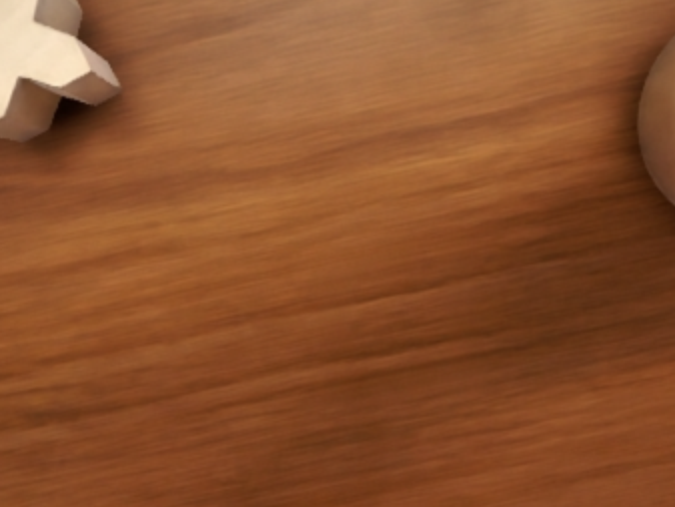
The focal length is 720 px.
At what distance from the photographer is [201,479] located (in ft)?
0.511

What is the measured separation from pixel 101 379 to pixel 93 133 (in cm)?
5.3

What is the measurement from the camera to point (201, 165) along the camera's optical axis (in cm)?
15.0

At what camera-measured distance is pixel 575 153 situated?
0.157 m

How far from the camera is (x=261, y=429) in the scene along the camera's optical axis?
0.156m

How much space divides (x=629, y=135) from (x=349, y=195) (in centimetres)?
6.0

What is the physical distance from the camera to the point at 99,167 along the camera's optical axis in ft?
0.487

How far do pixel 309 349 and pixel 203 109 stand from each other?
0.056 m

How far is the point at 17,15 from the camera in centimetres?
12.1

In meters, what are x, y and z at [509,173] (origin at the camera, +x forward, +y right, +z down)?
(0.156, 0.035, -0.017)

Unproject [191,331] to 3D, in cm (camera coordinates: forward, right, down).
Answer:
(15.3, -3.2, 1.7)

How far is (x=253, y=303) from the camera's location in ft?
0.504

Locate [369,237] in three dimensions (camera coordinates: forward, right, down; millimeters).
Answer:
(155, 6, -3)

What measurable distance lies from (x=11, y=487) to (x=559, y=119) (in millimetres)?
143

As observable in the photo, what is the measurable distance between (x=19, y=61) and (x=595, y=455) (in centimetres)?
14.2

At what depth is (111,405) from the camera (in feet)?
0.501

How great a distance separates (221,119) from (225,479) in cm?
7.9

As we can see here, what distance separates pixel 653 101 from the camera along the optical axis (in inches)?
5.89
